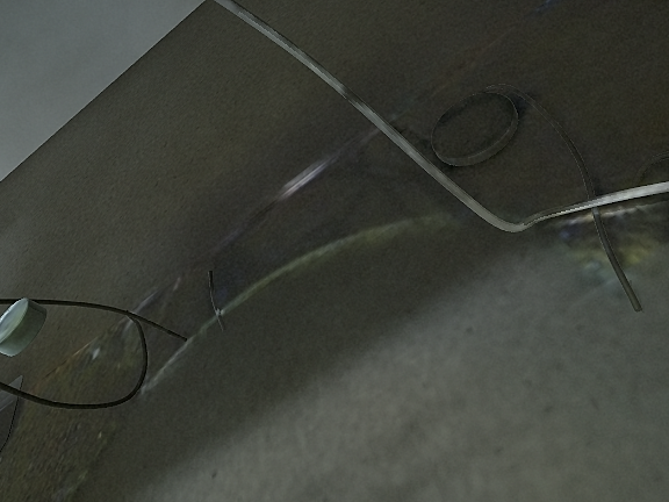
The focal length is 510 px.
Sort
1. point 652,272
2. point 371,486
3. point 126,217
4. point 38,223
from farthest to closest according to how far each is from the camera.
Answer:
point 38,223 → point 126,217 → point 371,486 → point 652,272

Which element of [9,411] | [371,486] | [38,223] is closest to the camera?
[371,486]

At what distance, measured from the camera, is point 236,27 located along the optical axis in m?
1.268

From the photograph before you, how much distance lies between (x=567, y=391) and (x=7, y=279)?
124.1cm

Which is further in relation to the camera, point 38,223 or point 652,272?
point 38,223

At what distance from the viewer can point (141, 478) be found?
620 mm

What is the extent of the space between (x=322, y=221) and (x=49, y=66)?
1.291 m

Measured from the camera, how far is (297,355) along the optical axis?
1.919ft

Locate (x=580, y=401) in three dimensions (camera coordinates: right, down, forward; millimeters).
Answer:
(191, 117, 395)

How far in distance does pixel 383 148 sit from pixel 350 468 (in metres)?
0.410

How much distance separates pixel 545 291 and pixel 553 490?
16.7cm

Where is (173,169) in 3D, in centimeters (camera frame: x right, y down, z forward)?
(-32.0, -16.3, 103.2)

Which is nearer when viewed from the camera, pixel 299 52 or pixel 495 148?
pixel 299 52

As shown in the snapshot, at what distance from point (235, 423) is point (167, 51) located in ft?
4.008

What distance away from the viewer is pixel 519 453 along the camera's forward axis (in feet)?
1.312

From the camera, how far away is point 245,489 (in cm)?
52.7

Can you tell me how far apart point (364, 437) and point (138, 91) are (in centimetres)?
125.5

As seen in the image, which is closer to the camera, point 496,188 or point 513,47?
point 496,188

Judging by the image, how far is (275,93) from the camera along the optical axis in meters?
0.961

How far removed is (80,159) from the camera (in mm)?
1383

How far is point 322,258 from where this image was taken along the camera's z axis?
648 mm

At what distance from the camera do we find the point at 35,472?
2.447 ft

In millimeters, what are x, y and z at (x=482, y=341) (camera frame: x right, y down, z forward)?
(136, 82, 468)
